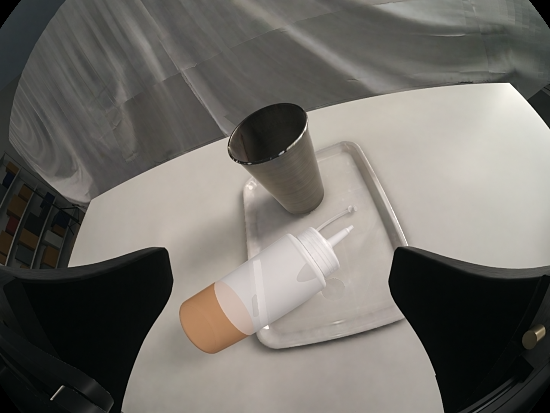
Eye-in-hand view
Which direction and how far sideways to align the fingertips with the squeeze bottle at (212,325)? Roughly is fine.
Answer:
Something like 6 cm to the left.
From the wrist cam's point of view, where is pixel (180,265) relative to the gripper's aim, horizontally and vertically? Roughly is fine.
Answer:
Approximately 16 cm to the left and 12 cm down.
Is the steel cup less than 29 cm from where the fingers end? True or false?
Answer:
true
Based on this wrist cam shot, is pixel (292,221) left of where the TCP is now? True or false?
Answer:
false
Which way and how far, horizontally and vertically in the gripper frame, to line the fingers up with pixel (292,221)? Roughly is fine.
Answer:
In the gripper frame, pointing the fingers straight at pixel (292,221) calls for a shift of 2 cm to the right and 4 cm down.
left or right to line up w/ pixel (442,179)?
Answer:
Going by the photo, right.
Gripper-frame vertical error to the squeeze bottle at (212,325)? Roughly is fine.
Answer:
Offset is 10 cm down.
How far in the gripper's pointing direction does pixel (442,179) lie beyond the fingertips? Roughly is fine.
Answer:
Something like 16 cm.
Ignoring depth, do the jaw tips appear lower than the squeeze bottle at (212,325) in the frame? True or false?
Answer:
False.
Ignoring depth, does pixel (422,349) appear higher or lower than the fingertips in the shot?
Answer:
Pixel (422,349) is lower in the shot.
